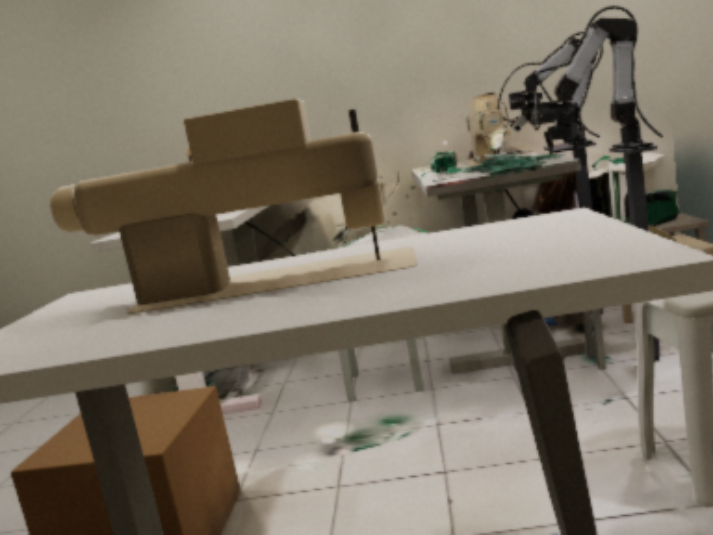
> I'm trying to tell which is farther from the camera, the point at [97, 333] or the point at [699, 424].
point at [699, 424]
> Camera distance of the point at [160, 457] (metres)? Number only.
1.52
> How far do you reckon the point at [541, 394] is from the point at [97, 333] (metres)? Number only.
0.63
